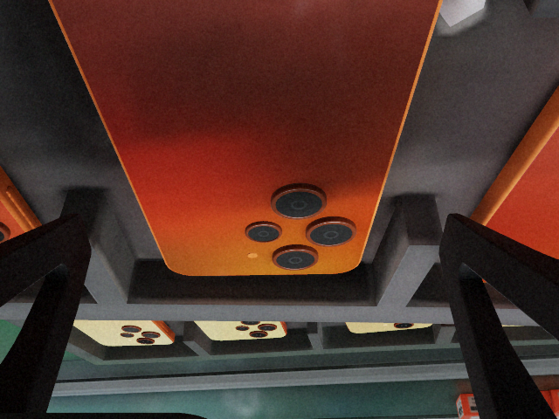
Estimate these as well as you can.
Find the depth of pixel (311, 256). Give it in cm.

It's about 17.7 centimetres away.

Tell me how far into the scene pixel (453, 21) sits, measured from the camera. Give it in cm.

Depth: 10.6 centimetres.

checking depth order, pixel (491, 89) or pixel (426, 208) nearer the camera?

That's pixel (491, 89).

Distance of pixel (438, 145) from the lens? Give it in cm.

14.2 centimetres.

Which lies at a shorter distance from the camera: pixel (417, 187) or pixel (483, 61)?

Going with pixel (483, 61).

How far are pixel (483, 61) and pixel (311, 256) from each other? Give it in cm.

My estimate is 9.0 centimetres.

